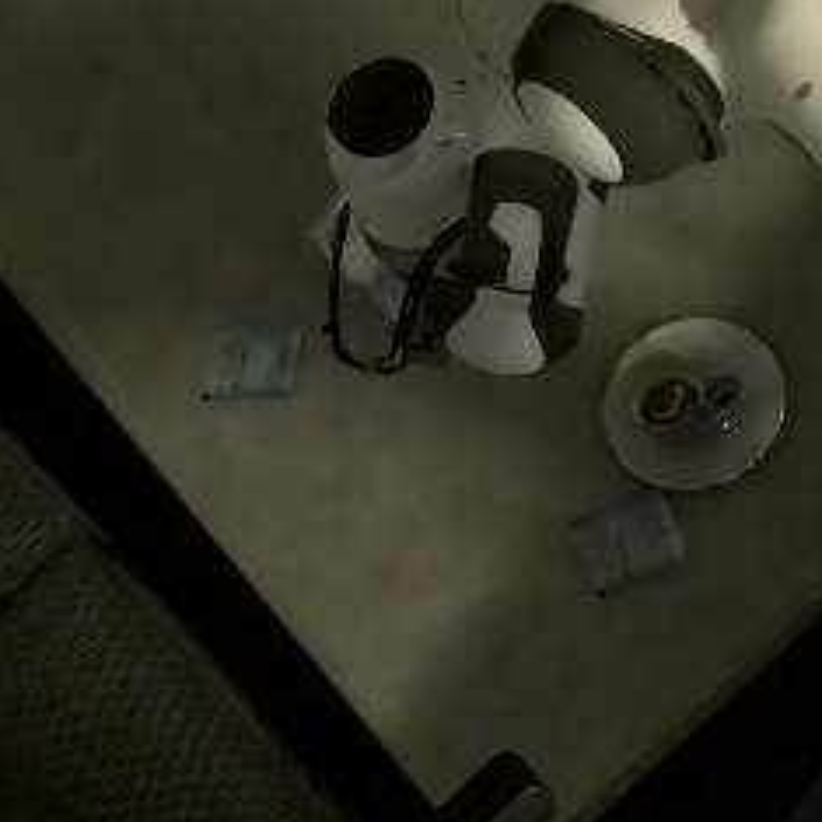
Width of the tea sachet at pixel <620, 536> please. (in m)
0.08m
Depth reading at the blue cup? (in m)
2.11m
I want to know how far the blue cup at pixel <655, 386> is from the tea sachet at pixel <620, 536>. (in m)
0.12m
